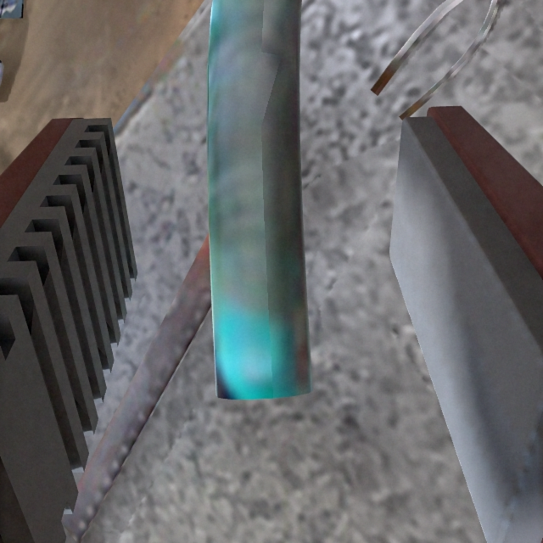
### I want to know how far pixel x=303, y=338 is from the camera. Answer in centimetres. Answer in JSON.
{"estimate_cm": 7.5}

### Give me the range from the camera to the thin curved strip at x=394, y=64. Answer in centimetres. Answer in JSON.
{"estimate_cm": 15.8}

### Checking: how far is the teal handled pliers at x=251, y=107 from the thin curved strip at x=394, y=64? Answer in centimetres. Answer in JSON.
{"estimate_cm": 9.6}

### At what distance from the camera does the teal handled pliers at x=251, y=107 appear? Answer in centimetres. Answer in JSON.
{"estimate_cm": 7.4}

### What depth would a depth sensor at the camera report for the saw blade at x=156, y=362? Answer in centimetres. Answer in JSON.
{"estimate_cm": 19.1}

